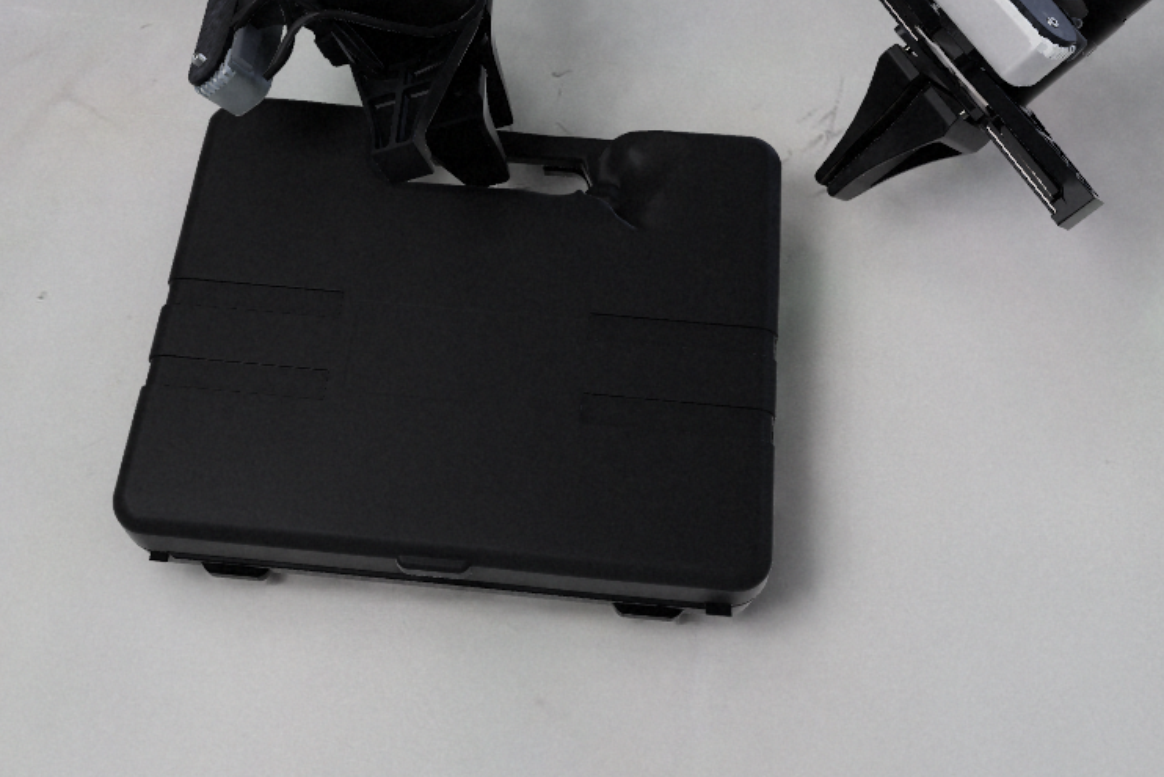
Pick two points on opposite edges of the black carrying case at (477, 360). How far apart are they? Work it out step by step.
Physical span ≈ 26.9 cm
Edges: (153, 334), (776, 384)
Span in pixels = sqrt((776 - 153)^2 + (384 - 334)^2) = 625 px
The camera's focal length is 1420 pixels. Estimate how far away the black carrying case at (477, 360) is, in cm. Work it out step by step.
Distance = focal length * physical span / span in pixels = 1420 * 26.9 / 625 = 61.1 cm
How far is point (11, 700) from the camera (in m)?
0.59
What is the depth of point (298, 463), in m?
0.59
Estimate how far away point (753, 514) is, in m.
0.57
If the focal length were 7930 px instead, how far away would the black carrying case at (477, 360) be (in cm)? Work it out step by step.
Distance = focal length * physical span / span in pixels = 7930 * 26.9 / 625 = 341.3 cm
